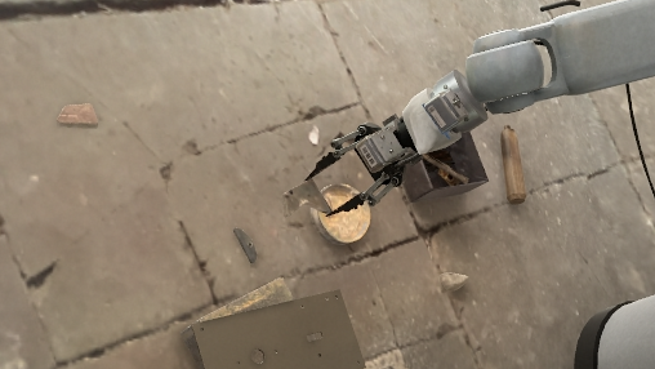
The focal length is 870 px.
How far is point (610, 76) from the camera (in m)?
1.02
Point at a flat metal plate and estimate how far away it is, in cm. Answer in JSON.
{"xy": [333, 316], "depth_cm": 113.9}
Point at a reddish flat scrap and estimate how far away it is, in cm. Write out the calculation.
Position in the image: (65, 116)
Endpoints: (59, 113), (95, 113)
Span in pixels = 95 - 59 = 36 px
Actual span ~ 4.4 cm
Depth = focal length * actual span / span in pixels = 870 * 4.4 / 36 = 106.3 cm
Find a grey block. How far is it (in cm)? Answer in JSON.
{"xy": [277, 285], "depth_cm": 111.0}
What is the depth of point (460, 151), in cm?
144.4
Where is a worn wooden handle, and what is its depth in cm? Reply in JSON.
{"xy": [512, 161], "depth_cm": 151.2}
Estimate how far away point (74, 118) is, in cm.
109.4
